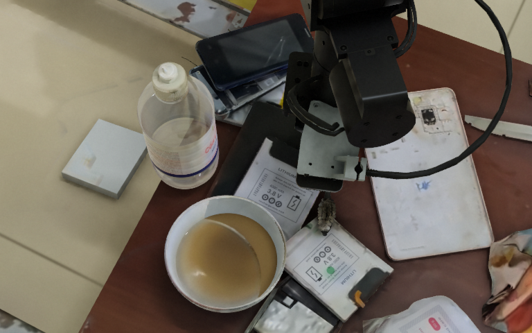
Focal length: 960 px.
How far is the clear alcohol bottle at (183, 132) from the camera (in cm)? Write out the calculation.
Physical span ≈ 6.6 cm
Edge pixels: (144, 140), (216, 126)
Span in pixels = √((216 - 144)² + (140 - 126)²) = 73 px
Distance from the camera = focal length × physical span / span in pixels = 960 × 6.6 / 73 = 86.8 cm
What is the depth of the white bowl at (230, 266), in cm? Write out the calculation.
Physical span ≈ 11.0 cm
Edge pixels: (183, 295), (268, 210)
Span in pixels = √((268 - 183)² + (295 - 210)²) = 120 px
Distance from the camera = focal length × physical span / span in pixels = 960 × 11.0 / 120 = 88.0 cm
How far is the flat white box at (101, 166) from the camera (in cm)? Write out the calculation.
Physical span ≈ 8.2 cm
Edge pixels: (88, 187), (125, 128)
Span in pixels = √((125 - 88)² + (187 - 128)²) = 70 px
Distance from the camera = focal length × physical span / span in pixels = 960 × 8.2 / 70 = 112.5 cm
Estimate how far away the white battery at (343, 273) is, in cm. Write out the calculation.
Physical span ≈ 9.4 cm
Edge pixels: (295, 233), (370, 297)
Span in pixels = √((370 - 295)² + (297 - 233)²) = 99 px
Distance from the camera = focal length × physical span / span in pixels = 960 × 9.4 / 99 = 91.2 cm
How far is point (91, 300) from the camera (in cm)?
104.6
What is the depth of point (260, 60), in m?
0.992
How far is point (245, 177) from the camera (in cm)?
95.1
